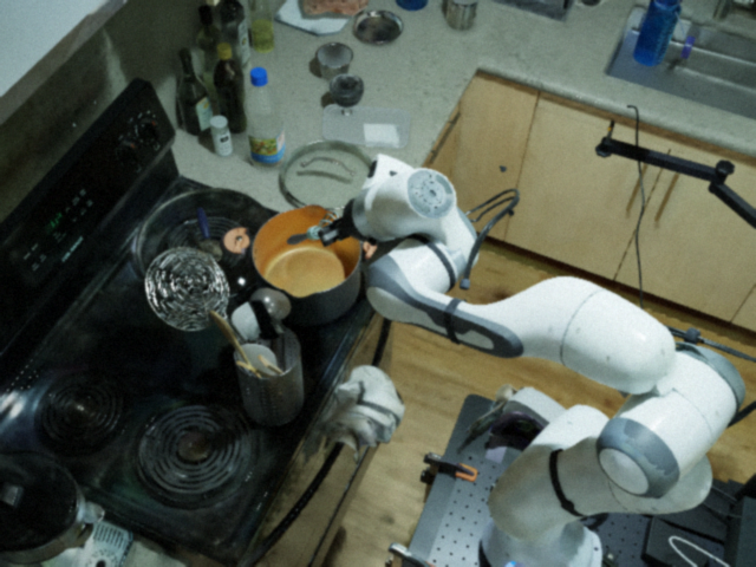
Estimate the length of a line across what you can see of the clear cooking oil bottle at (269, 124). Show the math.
Physical size ≈ 8.7 cm
Edges: (247, 128), (283, 123)
Size in the image = √((283 - 247)² + (128 - 123)²) = 36 px
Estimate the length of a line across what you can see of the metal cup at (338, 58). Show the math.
Physical size ≈ 9.5 cm
Edges: (320, 65), (353, 54)
Size in the image = √((353 - 320)² + (65 - 54)²) = 35 px
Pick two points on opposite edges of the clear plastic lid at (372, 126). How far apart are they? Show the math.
Physical size ≈ 22.4 cm
Edges: (322, 122), (408, 129)
Size in the image = √((408 - 322)² + (129 - 122)²) = 86 px
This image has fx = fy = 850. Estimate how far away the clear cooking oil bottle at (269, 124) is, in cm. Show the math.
Depth = focal length · physical size / size in the image = 850 · 8.7 / 36 = 205.4 cm
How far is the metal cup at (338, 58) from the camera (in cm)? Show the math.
Depth = focal length · physical size / size in the image = 850 · 9.5 / 35 = 230.7 cm
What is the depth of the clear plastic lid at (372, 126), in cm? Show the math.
Depth = focal length · physical size / size in the image = 850 · 22.4 / 86 = 221.4 cm
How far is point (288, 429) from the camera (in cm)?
165.9
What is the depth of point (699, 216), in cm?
245.4
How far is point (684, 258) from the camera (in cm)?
260.5
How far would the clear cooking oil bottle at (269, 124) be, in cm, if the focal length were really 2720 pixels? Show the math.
Depth = focal length · physical size / size in the image = 2720 · 8.7 / 36 = 657.3 cm
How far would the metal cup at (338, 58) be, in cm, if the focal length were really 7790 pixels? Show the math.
Depth = focal length · physical size / size in the image = 7790 · 9.5 / 35 = 2114.4 cm
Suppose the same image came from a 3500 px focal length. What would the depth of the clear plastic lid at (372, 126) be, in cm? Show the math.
Depth = focal length · physical size / size in the image = 3500 · 22.4 / 86 = 911.6 cm
